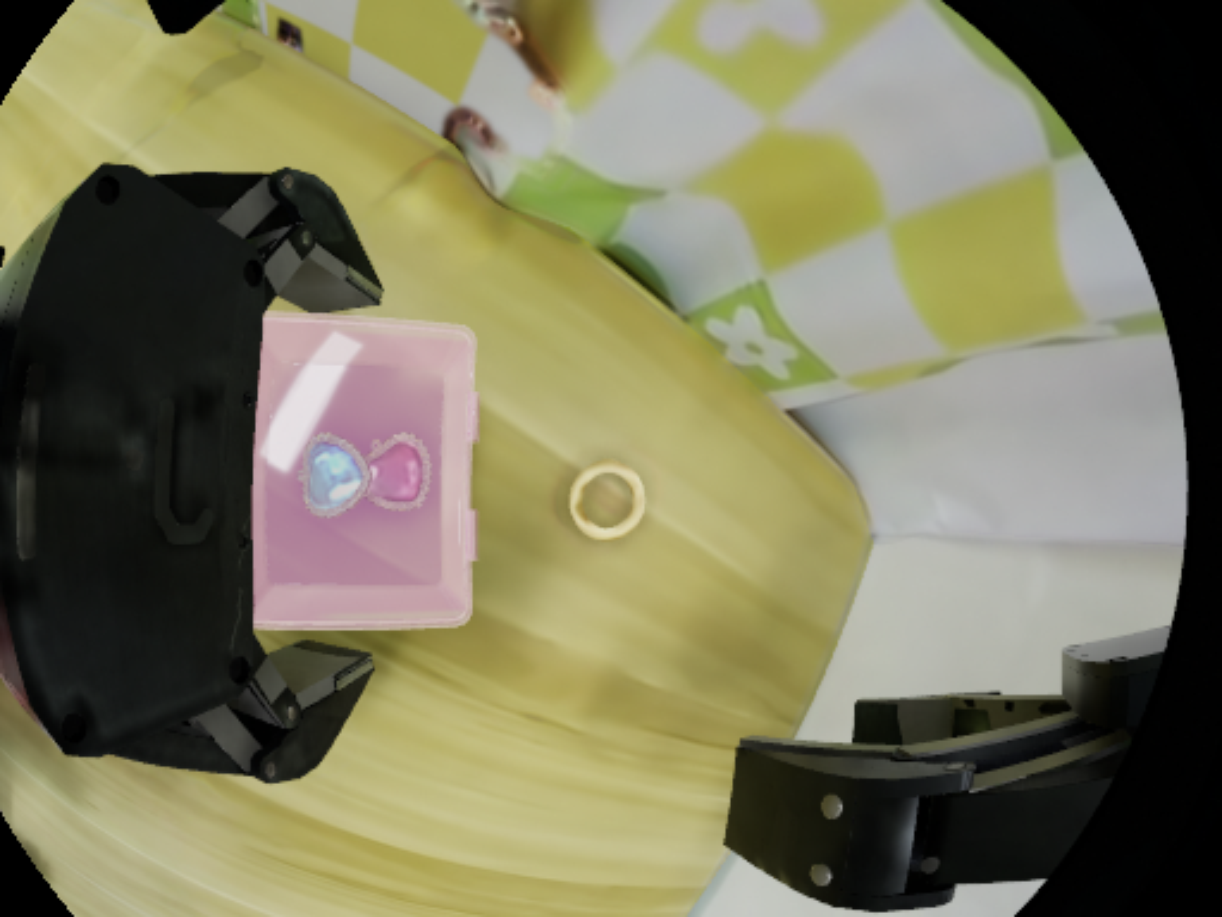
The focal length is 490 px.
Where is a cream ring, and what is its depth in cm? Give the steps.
Pixel: (631, 521)
Edges: (607, 458), (607, 542)
Size in pixels = 542 - 458 = 84 px
True size ≈ 4.0 cm
Depth = focal length × true size / size in pixels = 490 × 4.0 / 84 = 23.3 cm
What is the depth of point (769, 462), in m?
0.289
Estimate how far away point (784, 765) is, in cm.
7.8
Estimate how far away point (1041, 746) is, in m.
0.058
